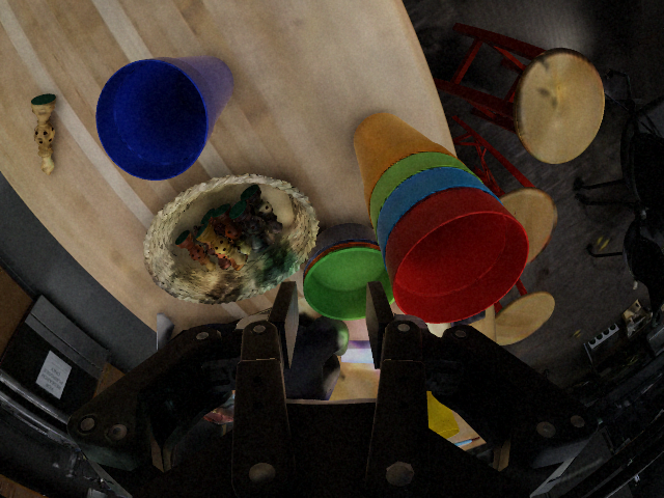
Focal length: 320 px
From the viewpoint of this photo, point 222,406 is 432 mm away.
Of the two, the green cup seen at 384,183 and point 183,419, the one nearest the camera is point 183,419.
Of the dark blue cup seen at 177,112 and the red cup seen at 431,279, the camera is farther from the dark blue cup.
